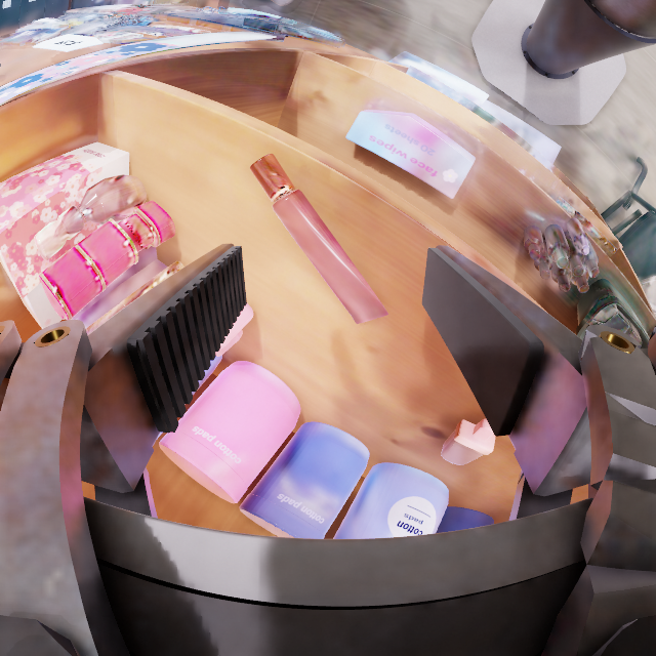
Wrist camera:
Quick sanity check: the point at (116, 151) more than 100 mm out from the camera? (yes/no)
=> yes
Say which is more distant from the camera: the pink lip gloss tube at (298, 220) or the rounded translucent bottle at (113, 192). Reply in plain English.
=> The farther one is the rounded translucent bottle.
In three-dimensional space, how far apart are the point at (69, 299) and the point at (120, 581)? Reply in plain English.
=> roughly 233 mm
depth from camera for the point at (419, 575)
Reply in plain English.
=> That's 16 mm.
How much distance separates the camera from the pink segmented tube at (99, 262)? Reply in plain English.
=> I'd estimate 191 mm.
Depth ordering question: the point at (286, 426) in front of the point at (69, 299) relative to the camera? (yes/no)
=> no
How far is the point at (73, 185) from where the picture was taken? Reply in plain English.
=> Depth: 180 mm.
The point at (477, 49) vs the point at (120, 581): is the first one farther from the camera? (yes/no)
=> yes
